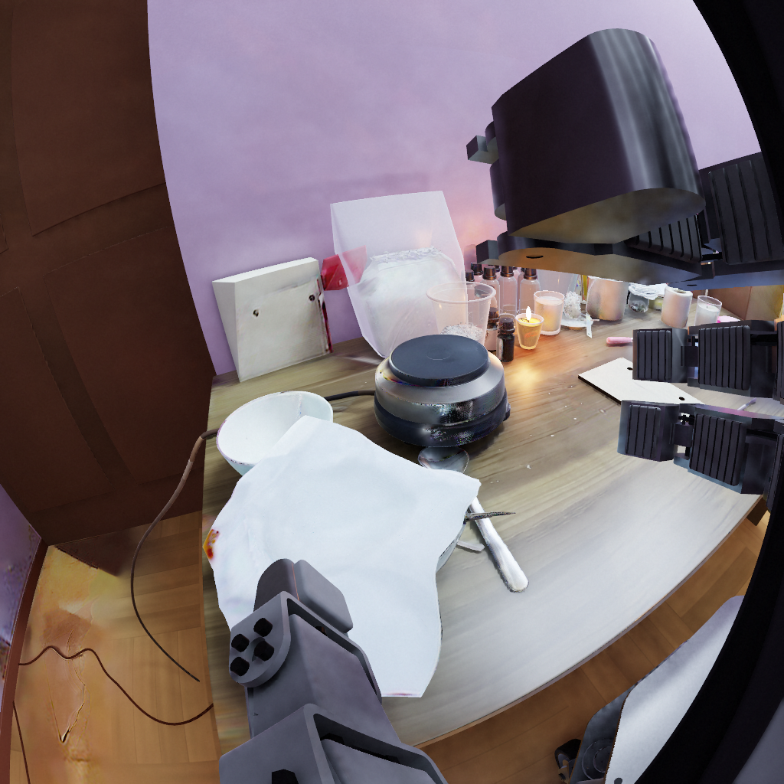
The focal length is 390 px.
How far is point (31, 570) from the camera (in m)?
0.95
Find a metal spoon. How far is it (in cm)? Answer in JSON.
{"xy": [517, 579], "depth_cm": 25.4}
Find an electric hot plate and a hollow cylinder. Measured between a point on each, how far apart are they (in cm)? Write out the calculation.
Electric hot plate: pixel (426, 379), depth ≈ 36.1 cm
Hollow cylinder: pixel (679, 302), depth ≈ 57.1 cm
Offset across the image ≈ 52.8 cm
Depth offset = 57.1 - 36.1 = 21.0 cm
Distance = sqrt(offset across the image^2 + depth offset^2) = sqrt(52.8^2 + 21.0^2) = 56.8 cm
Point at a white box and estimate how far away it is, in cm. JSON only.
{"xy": [280, 302], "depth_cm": 54.6}
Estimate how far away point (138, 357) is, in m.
0.99
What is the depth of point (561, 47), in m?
0.51
